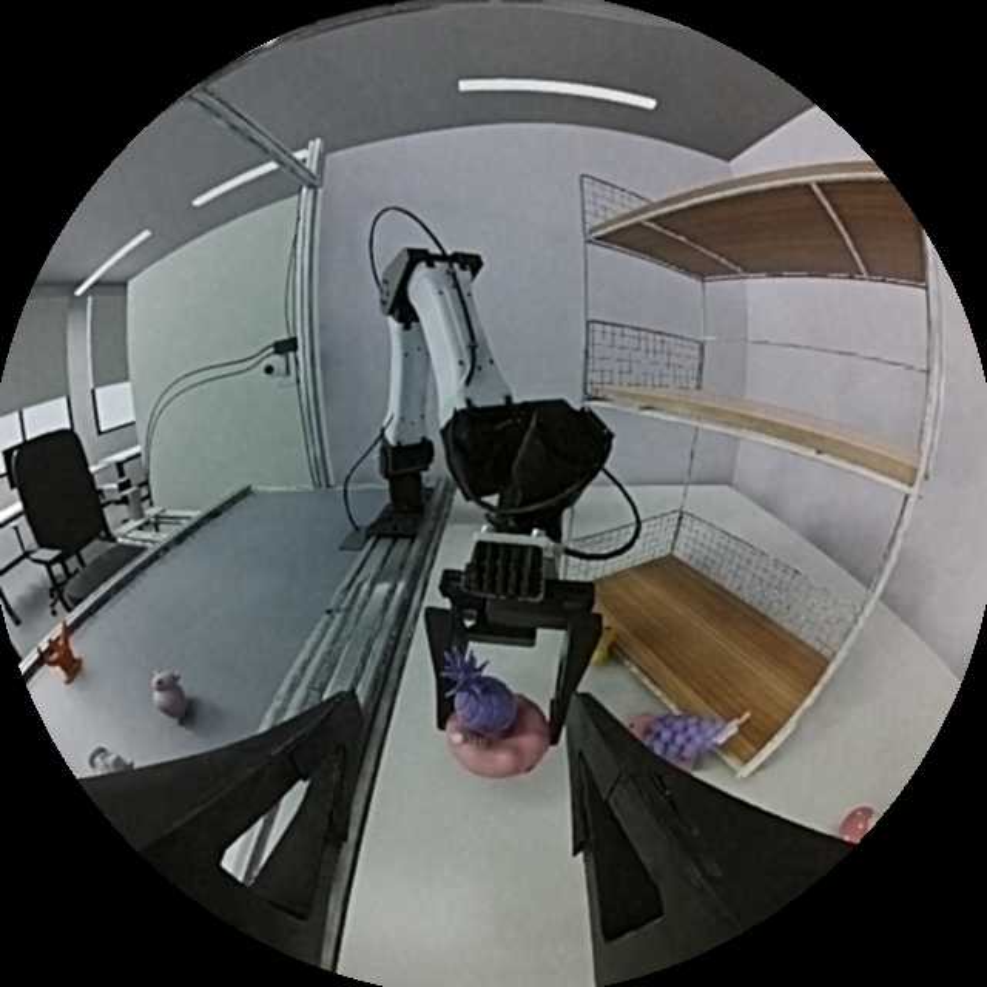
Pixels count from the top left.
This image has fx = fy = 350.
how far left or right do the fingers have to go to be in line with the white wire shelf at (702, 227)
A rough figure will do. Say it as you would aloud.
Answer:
right: eighteen centimetres
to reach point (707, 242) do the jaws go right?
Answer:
yes
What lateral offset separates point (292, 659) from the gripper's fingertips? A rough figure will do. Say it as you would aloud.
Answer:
left: twenty-one centimetres
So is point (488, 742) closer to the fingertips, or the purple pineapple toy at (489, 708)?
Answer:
the purple pineapple toy at (489, 708)
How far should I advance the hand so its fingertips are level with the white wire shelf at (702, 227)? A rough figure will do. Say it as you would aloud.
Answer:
seventeen centimetres
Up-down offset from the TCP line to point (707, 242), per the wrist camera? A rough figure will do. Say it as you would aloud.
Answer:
up: twenty-six centimetres
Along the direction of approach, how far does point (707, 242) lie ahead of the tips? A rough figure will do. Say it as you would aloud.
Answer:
nineteen centimetres
